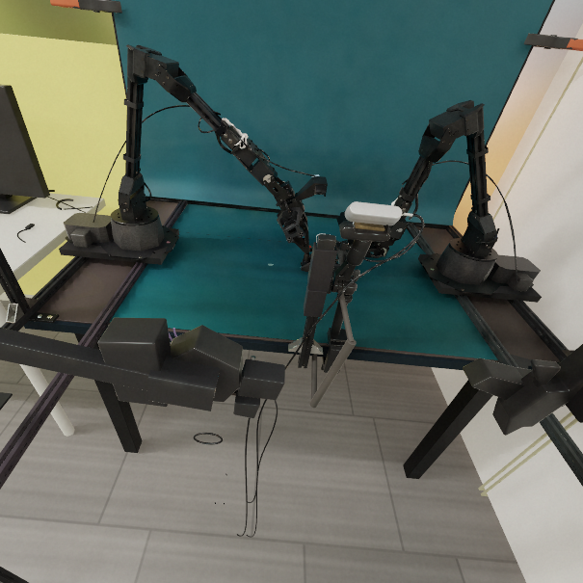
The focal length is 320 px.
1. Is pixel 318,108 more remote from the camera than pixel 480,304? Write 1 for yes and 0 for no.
1
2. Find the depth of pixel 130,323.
approx. 32.3 cm
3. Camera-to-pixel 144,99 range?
approx. 106.8 cm
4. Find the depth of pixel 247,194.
approx. 123.4 cm
